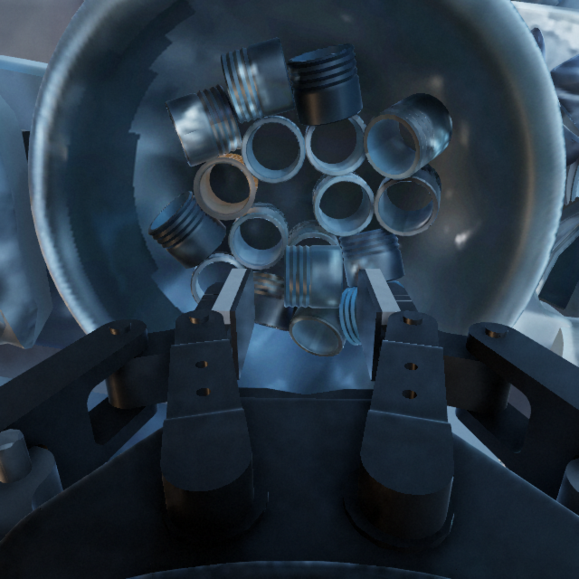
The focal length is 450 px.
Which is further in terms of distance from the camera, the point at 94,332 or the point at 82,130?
the point at 82,130

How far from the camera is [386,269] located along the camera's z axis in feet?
0.692

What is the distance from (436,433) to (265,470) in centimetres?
2.6

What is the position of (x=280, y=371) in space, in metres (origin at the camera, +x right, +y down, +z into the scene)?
(-0.005, 0.042, 0.228)

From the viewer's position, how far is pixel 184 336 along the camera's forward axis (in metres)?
0.106

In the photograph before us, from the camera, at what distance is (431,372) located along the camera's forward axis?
82mm

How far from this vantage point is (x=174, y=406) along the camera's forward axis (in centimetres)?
7.4

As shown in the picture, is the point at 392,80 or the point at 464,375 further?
the point at 392,80

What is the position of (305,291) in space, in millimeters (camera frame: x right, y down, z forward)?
(7, 1, 193)

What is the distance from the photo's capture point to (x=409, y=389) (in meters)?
0.078

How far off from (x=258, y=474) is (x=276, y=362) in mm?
167

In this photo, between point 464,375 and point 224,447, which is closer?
point 224,447

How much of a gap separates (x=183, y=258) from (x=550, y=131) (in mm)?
157

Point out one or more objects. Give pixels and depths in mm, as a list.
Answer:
- metal sleeve (322, 267): 191 mm

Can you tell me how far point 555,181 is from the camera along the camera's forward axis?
0.164 m

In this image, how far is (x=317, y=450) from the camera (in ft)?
0.238

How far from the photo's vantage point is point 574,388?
0.282 ft
